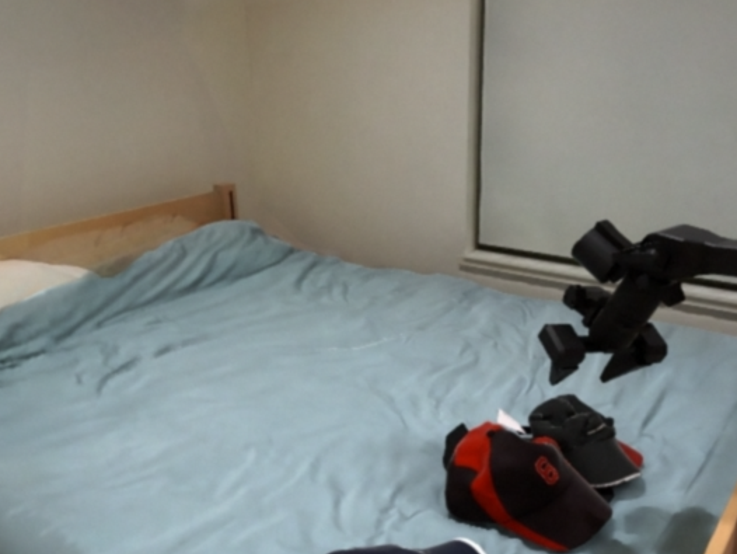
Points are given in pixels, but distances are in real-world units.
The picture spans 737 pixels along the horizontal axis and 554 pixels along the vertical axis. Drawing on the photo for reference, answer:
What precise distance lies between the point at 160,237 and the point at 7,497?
1.560 metres

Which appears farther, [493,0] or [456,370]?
[493,0]

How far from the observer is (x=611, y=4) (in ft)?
7.377

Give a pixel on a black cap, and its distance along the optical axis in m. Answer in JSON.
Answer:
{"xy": [596, 459], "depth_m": 1.184}

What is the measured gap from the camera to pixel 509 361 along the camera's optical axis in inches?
67.40

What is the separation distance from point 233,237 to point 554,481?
1513 millimetres

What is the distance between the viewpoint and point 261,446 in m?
1.376

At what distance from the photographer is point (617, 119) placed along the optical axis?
2.322 m

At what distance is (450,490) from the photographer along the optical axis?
1134 millimetres

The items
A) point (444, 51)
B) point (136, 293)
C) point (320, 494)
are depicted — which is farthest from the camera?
point (444, 51)

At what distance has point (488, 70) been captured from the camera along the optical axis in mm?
2543

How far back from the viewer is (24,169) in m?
2.402

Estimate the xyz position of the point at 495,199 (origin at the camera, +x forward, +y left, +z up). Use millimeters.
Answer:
(2652, -456, 275)

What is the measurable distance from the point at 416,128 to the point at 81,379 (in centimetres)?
152.1

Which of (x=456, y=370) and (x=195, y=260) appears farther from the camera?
(x=195, y=260)

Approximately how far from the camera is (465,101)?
254.6 cm

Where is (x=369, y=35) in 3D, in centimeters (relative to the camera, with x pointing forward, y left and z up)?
(271.2, -0.5, 86.4)

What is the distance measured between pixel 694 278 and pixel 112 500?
6.048 feet
